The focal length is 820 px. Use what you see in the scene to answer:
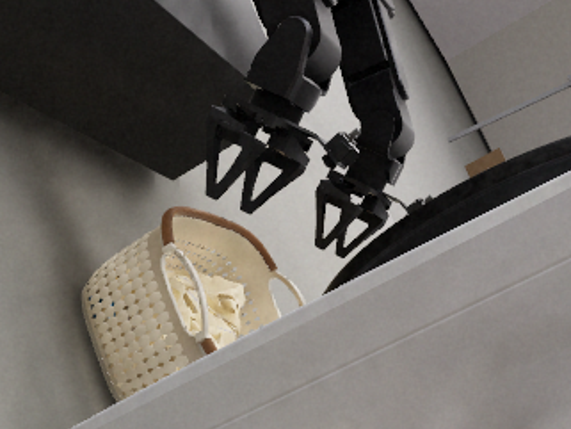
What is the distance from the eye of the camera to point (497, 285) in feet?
1.837

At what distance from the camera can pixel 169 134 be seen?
115.7 centimetres

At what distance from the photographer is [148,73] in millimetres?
1025

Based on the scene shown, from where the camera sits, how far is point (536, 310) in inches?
21.39

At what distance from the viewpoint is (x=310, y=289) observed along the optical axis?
5.760 ft

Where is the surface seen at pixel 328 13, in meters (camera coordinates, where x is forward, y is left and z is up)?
(0.879, -0.045, 0.209)

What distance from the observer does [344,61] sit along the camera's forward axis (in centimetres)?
114.7

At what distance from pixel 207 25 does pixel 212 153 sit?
28.8 centimetres

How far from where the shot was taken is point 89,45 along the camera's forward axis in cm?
94.4

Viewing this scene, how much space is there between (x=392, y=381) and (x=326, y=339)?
6.1 cm

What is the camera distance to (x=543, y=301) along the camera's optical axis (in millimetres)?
543

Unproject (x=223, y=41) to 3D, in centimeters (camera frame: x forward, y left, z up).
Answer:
(109.0, 8.1, 22.3)

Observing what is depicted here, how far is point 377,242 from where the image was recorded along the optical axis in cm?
69.5

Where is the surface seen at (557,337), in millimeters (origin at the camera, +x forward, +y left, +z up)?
(534, -179, -81)
